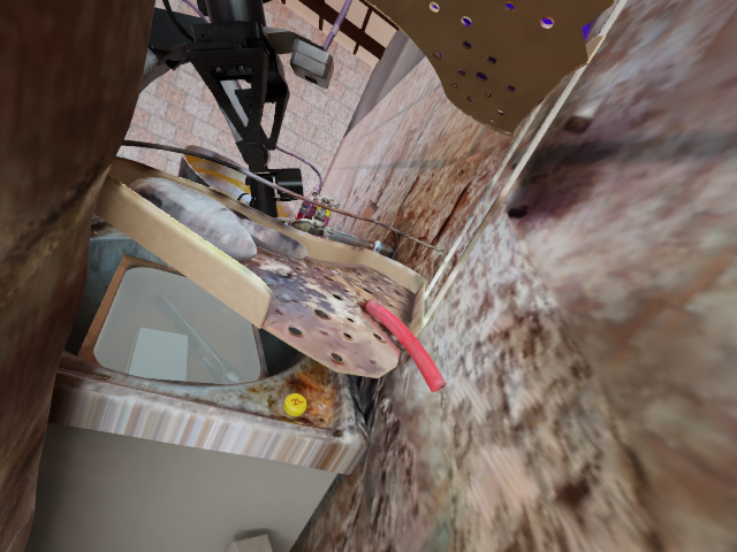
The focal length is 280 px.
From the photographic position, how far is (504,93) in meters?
0.246

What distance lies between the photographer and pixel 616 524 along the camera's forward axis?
135 mm

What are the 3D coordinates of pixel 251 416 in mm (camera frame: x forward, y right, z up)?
(313, -133, -161)

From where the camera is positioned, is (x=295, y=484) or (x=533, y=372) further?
(x=295, y=484)

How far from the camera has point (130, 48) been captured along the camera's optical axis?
0.426ft

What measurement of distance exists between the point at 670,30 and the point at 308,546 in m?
0.667

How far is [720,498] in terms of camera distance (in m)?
0.113

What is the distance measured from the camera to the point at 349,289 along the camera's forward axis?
0.908ft

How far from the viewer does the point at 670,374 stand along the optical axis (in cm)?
13.8

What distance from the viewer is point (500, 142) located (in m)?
0.347

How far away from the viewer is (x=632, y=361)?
6.03 inches

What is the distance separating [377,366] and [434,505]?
0.151 meters

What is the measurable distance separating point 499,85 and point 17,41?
0.286 meters

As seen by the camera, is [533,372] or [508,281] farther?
[508,281]

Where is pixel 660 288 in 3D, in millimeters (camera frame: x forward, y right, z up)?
(154, 164, -7)

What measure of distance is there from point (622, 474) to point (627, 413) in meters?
0.030

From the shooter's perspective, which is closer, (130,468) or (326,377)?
(130,468)

